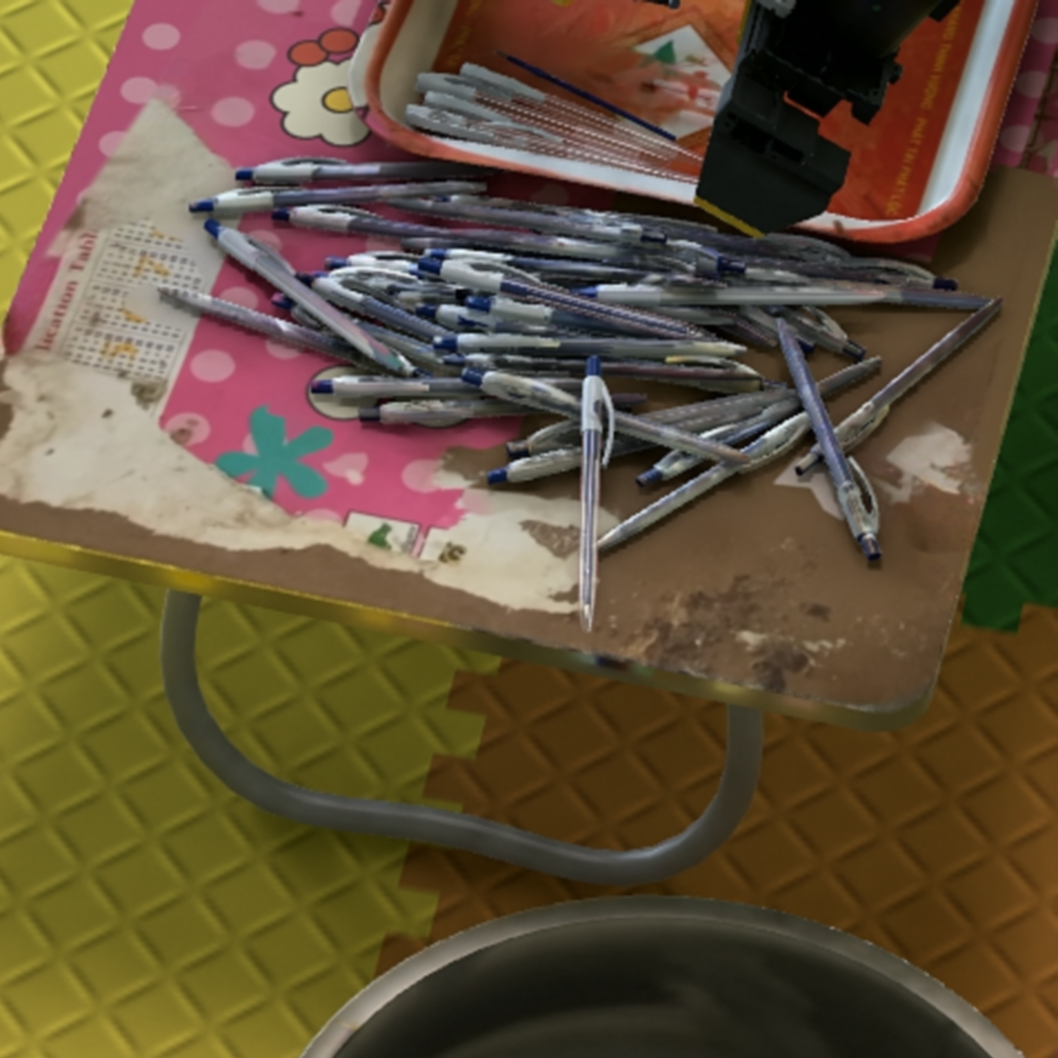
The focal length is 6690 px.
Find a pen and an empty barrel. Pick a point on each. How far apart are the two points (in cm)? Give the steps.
Pen: pixel (730, 265), depth: about 324.9 cm
Empty barrel: pixel (463, 87), depth: about 335.2 cm
Gap across the image: about 15.7 cm
Depth gap = 335.2 - 324.9 = 10.3 cm
Distance = sqrt(gap across the image^2 + depth gap^2) = sqrt(15.7^2 + 10.3^2) = 18.8 cm
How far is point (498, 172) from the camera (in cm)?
332.7
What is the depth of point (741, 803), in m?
3.318
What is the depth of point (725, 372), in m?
3.220
